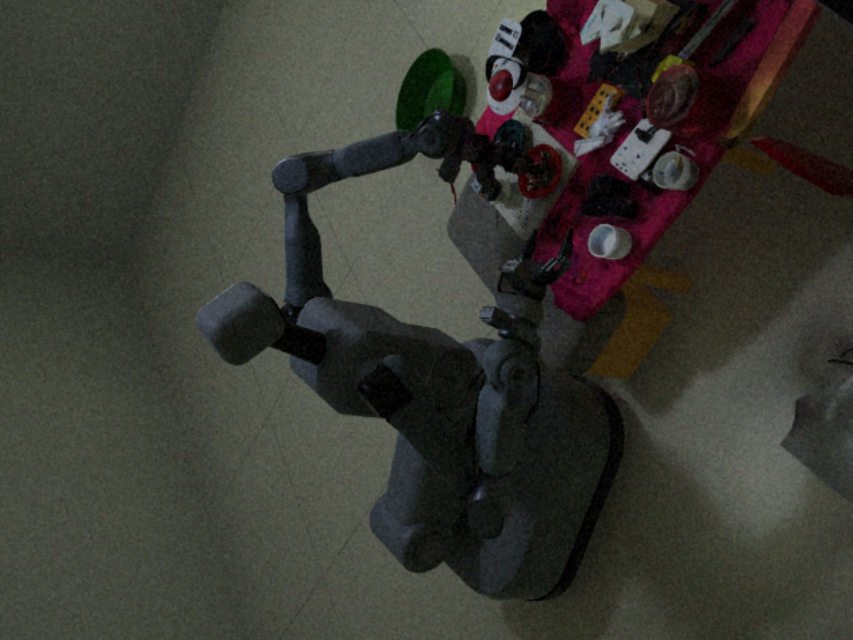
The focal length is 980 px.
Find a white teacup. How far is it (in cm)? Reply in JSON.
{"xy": [674, 176], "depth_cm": 200.2}
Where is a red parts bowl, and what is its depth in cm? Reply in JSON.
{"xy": [535, 155], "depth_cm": 237.4}
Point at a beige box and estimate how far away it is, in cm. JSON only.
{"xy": [620, 23], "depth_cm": 206.9}
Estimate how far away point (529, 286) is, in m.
1.932
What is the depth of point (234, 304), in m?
2.008
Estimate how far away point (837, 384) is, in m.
2.015
